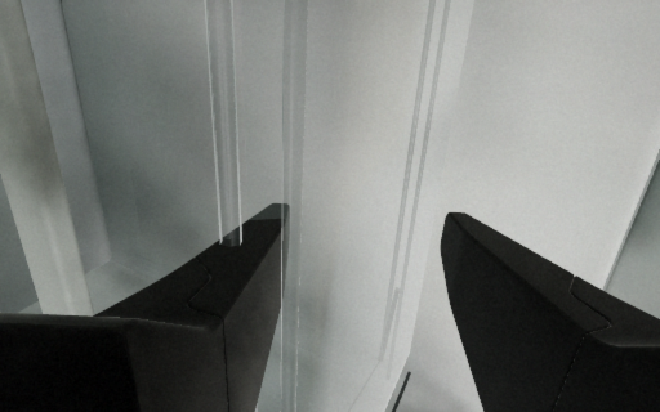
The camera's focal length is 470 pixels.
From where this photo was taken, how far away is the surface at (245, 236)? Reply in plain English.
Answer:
Measured from the camera, the surface at (245, 236) is 8.5 centimetres away.
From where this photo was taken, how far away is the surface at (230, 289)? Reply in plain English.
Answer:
Measured from the camera, the surface at (230, 289) is 6.5 centimetres away.
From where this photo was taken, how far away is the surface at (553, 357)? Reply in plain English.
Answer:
Measured from the camera, the surface at (553, 357) is 6.6 centimetres away.
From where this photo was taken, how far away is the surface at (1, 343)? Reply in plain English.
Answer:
Measured from the camera, the surface at (1, 343) is 3.5 centimetres away.
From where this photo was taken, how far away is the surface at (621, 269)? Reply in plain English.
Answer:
Measured from the camera, the surface at (621, 269) is 23.7 centimetres away.
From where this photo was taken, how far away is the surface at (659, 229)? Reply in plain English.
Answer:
Measured from the camera, the surface at (659, 229) is 22.2 centimetres away.
